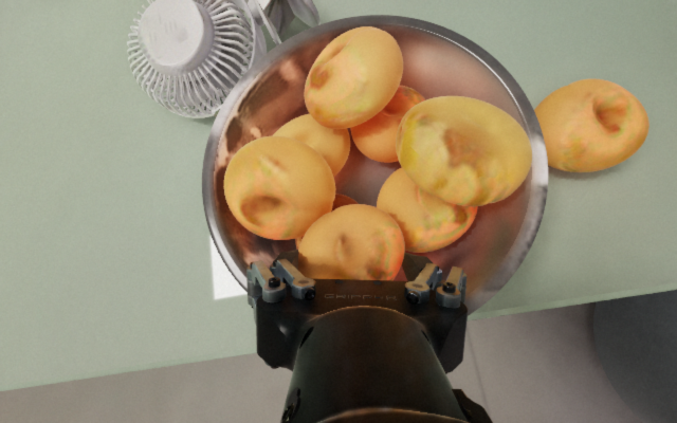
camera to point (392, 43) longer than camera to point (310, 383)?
Yes.

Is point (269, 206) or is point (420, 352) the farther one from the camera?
Farther: point (269, 206)

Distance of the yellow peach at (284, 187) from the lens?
It's about 182 mm away.

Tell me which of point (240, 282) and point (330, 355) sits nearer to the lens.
point (330, 355)

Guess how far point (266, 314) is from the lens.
105 mm or so.

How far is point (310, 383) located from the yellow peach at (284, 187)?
Approximately 137 mm.

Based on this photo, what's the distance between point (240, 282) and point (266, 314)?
I get 101 mm.

